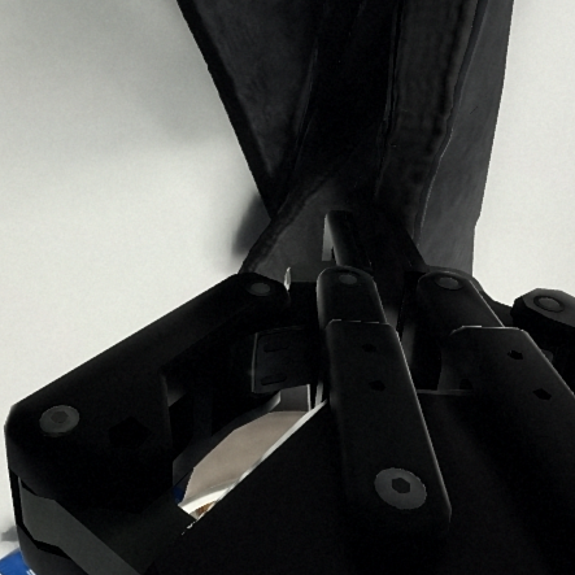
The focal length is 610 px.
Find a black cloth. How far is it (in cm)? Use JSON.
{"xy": [361, 78], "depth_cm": 18.9}
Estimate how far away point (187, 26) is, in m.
0.21
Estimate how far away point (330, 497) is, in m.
0.08
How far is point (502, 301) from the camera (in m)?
0.30
